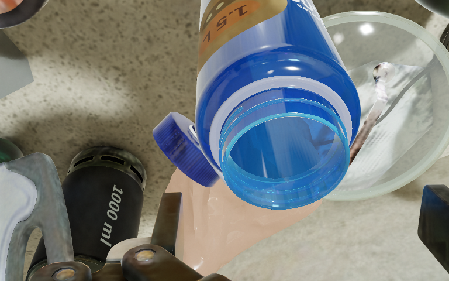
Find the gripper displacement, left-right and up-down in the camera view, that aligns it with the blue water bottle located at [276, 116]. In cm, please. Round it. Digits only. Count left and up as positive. (0, 2)
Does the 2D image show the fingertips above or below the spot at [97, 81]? below
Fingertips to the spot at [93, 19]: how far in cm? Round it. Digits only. 36
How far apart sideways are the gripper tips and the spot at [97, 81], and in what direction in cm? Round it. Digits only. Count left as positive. 16
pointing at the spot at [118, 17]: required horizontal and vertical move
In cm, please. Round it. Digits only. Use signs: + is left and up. (13, 5)
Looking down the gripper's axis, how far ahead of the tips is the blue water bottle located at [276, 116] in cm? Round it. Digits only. 4
